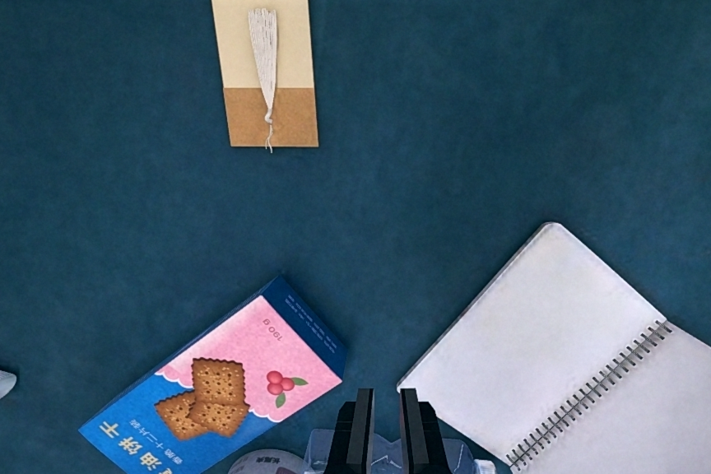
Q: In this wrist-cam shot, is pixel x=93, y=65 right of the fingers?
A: No
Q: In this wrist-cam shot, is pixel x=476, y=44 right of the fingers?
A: Yes
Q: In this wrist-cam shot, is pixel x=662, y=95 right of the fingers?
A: Yes
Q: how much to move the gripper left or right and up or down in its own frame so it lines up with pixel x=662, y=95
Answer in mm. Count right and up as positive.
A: [215, 157]
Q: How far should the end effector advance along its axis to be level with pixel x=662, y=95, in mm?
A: 148
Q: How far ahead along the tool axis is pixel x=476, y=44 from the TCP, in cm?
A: 14.7
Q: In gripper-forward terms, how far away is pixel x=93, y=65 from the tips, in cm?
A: 14.6
